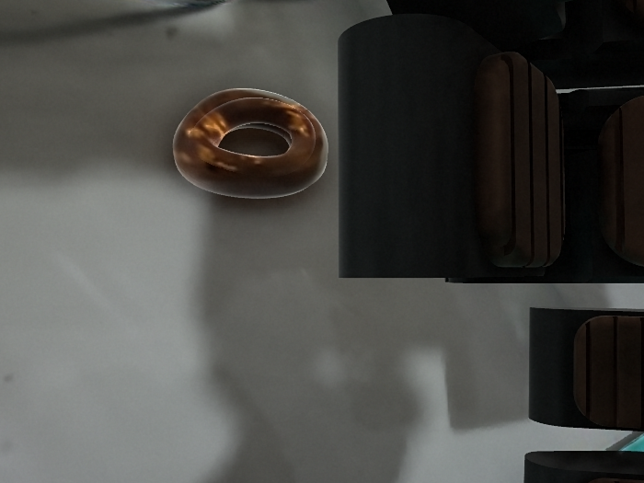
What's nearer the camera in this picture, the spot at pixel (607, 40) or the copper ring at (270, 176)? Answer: I'd say the spot at pixel (607, 40).
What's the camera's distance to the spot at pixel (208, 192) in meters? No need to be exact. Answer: 0.16 m.
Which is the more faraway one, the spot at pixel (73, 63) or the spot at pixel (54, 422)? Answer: The spot at pixel (73, 63) is further.
